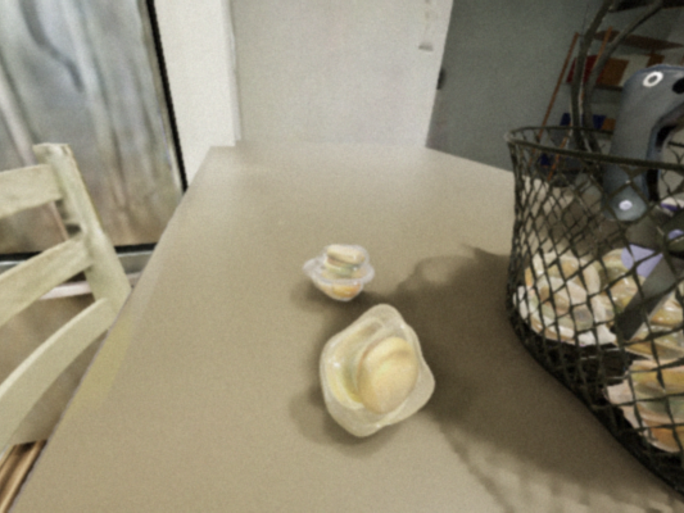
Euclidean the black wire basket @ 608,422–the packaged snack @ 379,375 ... 0.104 metres
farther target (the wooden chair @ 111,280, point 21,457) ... point 21,457
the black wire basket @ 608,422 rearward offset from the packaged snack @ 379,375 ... 0.022 metres
